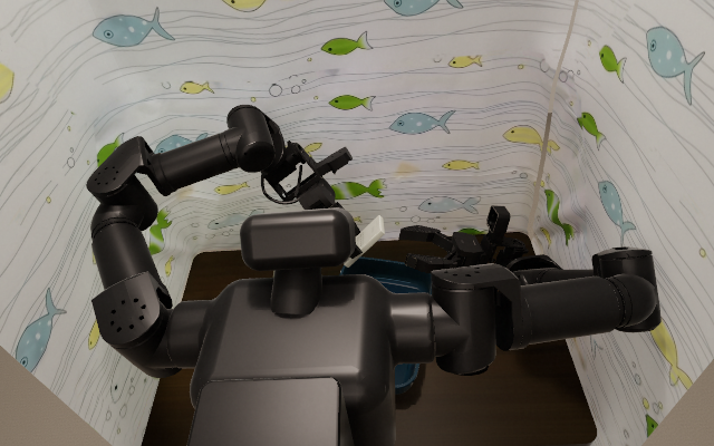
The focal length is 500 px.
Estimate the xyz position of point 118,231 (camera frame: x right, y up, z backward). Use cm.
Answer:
(-40.3, -1.4, -84.3)

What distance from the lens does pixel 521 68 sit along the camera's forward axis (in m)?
1.07

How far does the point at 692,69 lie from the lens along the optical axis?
2.215 ft

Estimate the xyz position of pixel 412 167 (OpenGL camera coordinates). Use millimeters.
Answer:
(141, 141, -1268)

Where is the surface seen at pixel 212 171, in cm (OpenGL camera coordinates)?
(-27.5, 9.9, -94.9)

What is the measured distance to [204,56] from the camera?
1.01 metres

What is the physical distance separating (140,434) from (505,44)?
116.7 centimetres

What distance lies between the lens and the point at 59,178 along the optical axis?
896mm

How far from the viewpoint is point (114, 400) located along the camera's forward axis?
1027 mm

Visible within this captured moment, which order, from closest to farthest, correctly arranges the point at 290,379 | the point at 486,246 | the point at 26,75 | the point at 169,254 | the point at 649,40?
the point at 290,379, the point at 649,40, the point at 26,75, the point at 486,246, the point at 169,254

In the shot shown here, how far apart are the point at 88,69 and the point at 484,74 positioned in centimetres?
80.4

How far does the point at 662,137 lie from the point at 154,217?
34.76 inches

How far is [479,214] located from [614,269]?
0.62 metres

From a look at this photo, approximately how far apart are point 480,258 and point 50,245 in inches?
32.43

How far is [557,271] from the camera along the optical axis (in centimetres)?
97.5

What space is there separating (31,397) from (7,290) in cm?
160.3

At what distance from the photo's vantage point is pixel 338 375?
597 millimetres

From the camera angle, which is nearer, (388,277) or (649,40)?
(649,40)

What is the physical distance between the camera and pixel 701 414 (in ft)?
5.79

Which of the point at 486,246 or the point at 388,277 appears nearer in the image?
the point at 486,246

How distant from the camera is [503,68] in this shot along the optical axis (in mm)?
1073

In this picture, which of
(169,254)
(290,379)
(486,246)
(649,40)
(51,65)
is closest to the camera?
(290,379)
